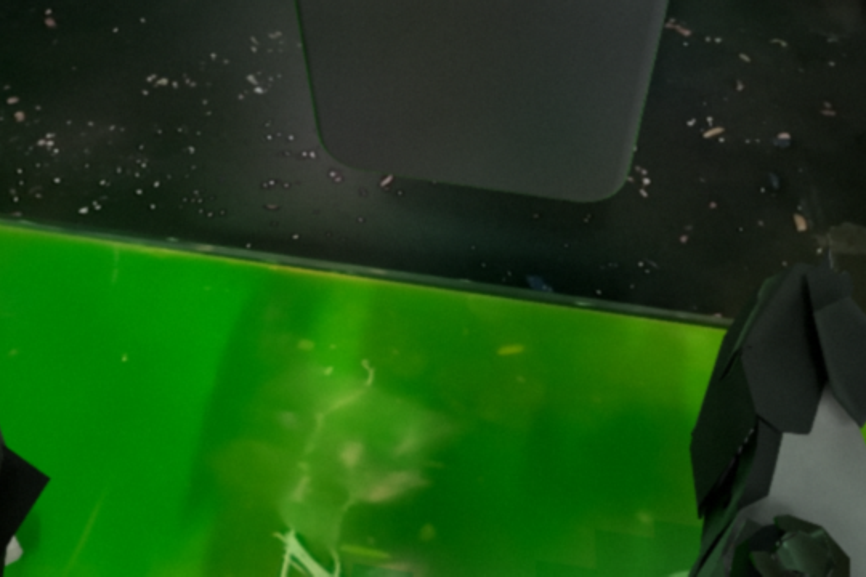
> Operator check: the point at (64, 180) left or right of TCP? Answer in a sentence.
To line up with the point at (64, 180), the gripper must shift left.
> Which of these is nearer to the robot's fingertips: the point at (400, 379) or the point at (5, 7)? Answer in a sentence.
Between the point at (5, 7) and the point at (400, 379), the end-of-arm tool is nearest to the point at (400, 379).
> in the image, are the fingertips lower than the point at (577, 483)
No.
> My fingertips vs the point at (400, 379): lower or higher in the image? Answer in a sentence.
In the image, the fingertips appear higher than the point at (400, 379).
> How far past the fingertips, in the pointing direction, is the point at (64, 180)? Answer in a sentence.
Looking down the gripper's axis, the fingertips are behind the point at (64, 180) by 5.7 inches.
